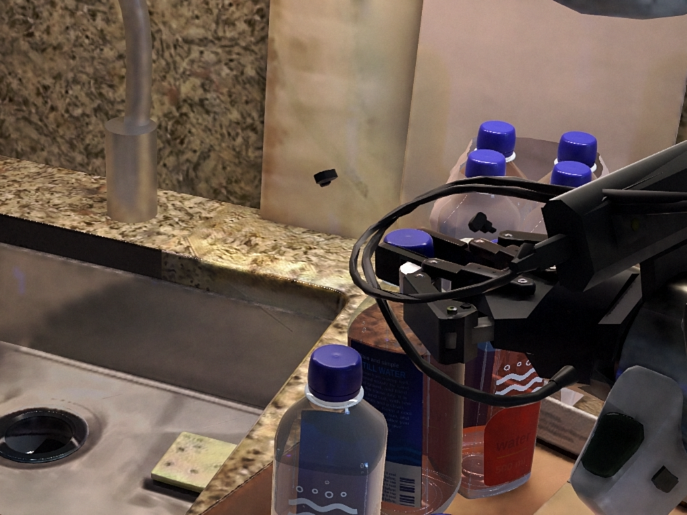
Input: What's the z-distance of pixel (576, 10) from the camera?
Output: Relative to the camera, pixel (576, 10) sits at a depth of 415 millimetres.
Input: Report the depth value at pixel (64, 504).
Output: The camera sees pixel (64, 504) at a depth of 1134 millimetres.
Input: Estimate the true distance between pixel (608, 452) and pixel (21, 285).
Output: The distance of pixel (608, 452) from pixel (21, 285) is about 811 millimetres.
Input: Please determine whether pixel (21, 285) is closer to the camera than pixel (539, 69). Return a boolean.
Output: False
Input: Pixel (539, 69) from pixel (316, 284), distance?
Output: Pixel (539, 69) and pixel (316, 284) sit about 269 millimetres from each other.
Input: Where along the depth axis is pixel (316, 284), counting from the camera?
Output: Along the camera's viewing axis, pixel (316, 284) is 1203 millimetres out.
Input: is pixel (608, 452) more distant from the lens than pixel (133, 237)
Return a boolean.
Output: False
